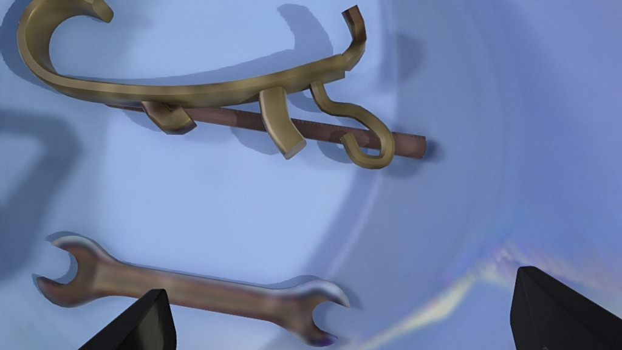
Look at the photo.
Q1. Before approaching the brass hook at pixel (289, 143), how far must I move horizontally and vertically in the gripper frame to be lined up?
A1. To line the gripper up with the brass hook at pixel (289, 143) in its own frame, it should move 14 mm to the left and 29 mm down.

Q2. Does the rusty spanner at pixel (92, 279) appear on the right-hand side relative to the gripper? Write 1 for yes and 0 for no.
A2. 0

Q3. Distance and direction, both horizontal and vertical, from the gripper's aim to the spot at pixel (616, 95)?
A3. It needs 98 mm to the right and 0 mm up.

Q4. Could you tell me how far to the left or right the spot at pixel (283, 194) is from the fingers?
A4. It comes to 17 mm to the left.

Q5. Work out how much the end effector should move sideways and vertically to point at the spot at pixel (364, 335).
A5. About 17 mm to the right and 103 mm down.

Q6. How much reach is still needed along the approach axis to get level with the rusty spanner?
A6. It's 102 mm.

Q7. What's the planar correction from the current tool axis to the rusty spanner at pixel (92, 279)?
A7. To line the gripper up with the rusty spanner at pixel (92, 279) in its own frame, it should move 96 mm to the left and 84 mm down.

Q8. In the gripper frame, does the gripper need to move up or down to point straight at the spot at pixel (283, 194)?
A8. To aim directly at the spot at pixel (283, 194), the end effector must shift, in its own frame, down.

